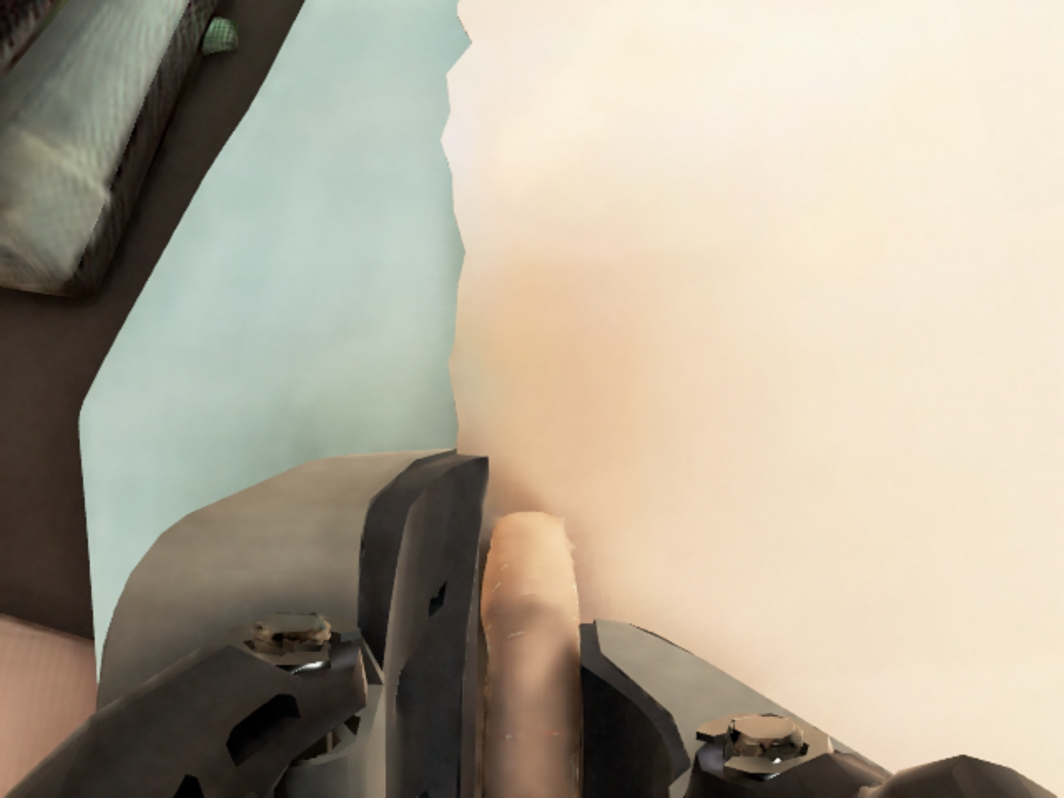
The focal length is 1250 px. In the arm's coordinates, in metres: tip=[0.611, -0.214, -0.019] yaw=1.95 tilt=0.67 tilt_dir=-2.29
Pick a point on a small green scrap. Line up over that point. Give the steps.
Small green scrap: at (216, 32)
Going straight down, the gripper lands at: (637, 717)
Offset right in the picture ≈ -0.084 m
Offset up in the picture ≈ 0.139 m
Picture right, in the arm's axes = (cos(yaw), sin(yaw)) = (cos(1.95), sin(1.95)) = (-0.370, 0.929)
Picture up, in the arm's axes = (-sin(yaw), cos(yaw)) = (-0.929, -0.370)
Move = offset right × picture right + offset up × picture up = -0.084 × (-0.370, 0.929) + 0.139 × (-0.929, -0.370) = (-0.098, -0.129) m
Target = tip + move = (0.611, -0.214) + (-0.098, -0.129) = (0.513, -0.343) m
Distance to move = √((-0.098)² + (-0.129)²) = 0.162 m
Lined up before the move (within 0.02 m)? 0.162 ≥ 0.02, so no
